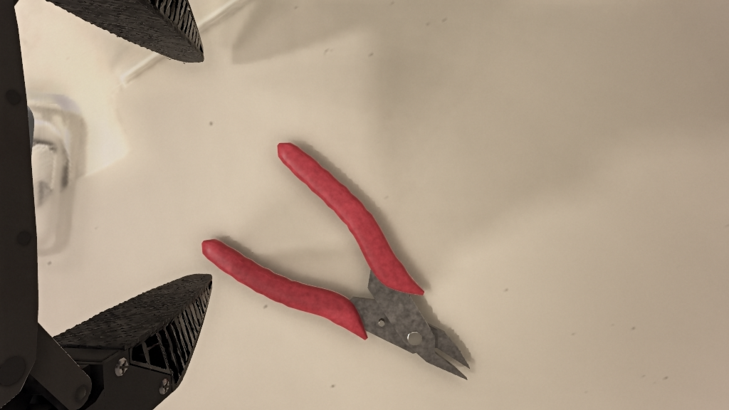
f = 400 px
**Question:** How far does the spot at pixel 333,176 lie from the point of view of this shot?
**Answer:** Approximately 19.0 cm.

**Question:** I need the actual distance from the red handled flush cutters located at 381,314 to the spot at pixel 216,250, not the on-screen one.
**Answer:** Approximately 8.6 cm.

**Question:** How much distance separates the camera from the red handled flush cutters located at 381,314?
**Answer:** Approximately 19.8 cm.

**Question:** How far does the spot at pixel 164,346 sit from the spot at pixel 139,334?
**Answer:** Approximately 1.5 cm.

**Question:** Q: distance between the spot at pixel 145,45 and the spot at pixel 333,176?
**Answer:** Approximately 9.1 cm.

